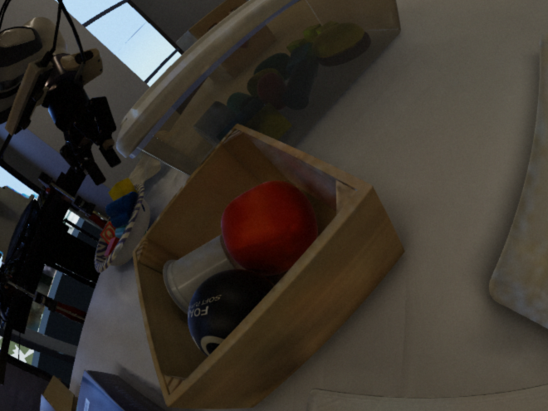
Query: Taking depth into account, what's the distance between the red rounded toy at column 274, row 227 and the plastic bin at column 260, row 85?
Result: ~11.4 cm
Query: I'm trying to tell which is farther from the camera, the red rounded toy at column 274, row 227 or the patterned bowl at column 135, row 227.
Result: The patterned bowl
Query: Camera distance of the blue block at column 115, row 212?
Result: ~31.6 cm
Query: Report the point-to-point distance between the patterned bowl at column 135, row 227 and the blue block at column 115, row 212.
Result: ~3.6 cm
